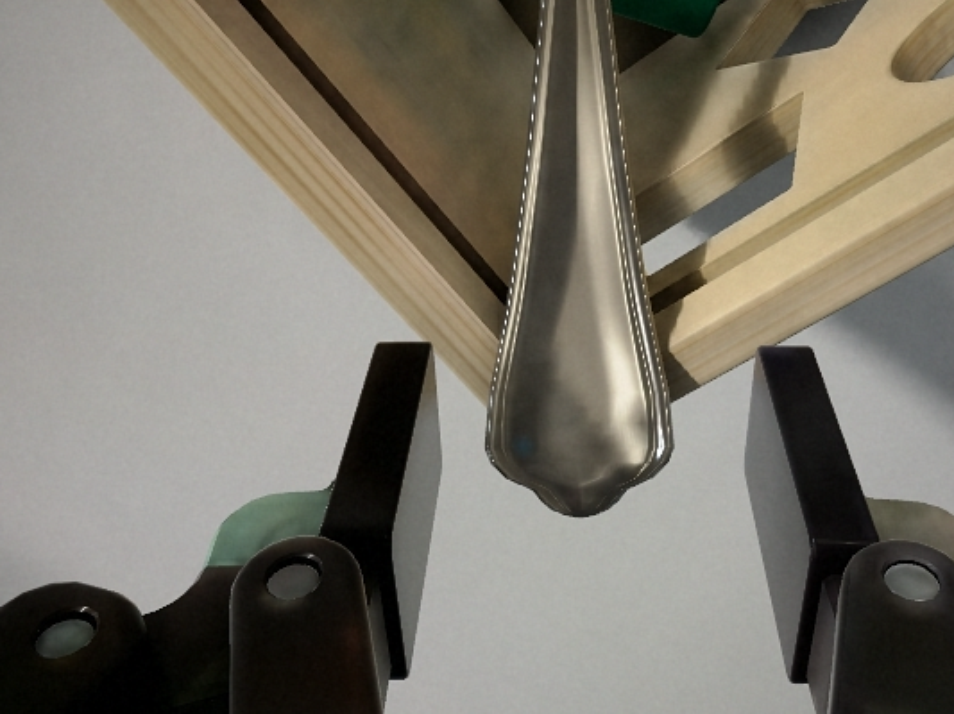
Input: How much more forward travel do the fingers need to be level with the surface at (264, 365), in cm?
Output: 15.4 cm
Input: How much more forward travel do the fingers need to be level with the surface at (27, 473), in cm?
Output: 15.6 cm
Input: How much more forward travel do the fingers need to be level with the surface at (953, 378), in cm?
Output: 14.9 cm
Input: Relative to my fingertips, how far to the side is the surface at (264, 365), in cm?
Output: left: 9.9 cm
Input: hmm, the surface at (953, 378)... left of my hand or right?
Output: right
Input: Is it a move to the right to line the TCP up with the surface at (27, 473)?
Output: no
